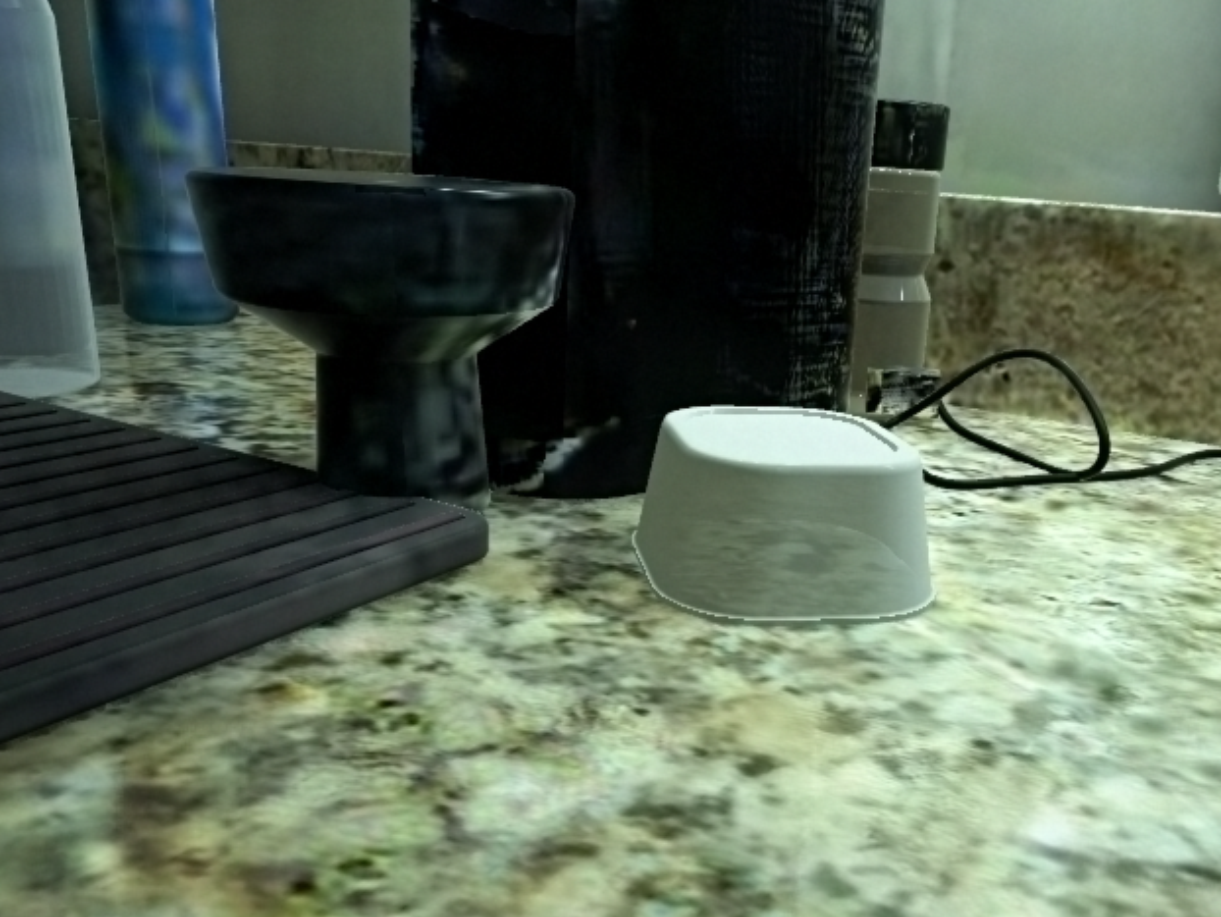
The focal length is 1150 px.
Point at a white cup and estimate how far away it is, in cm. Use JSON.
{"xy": [750, 523], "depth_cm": 29.0}
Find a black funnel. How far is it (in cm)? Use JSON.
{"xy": [403, 266], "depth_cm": 29.4}
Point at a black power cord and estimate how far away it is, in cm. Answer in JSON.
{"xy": [886, 389], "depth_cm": 52.8}
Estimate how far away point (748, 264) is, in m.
0.398
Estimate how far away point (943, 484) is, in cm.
42.8
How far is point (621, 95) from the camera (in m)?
0.346
